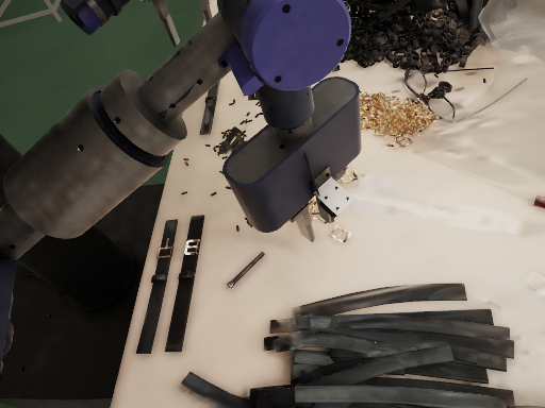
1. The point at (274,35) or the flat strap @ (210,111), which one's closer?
The point at (274,35)
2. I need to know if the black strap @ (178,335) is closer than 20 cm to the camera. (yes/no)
No
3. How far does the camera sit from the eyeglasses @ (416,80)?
~68.0 cm
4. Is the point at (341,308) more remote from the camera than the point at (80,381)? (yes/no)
No
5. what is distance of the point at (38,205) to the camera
~28.7 cm
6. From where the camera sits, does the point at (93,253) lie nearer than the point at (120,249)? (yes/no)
Yes
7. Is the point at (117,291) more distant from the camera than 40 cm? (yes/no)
Yes
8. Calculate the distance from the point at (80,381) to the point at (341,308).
~70.0 cm
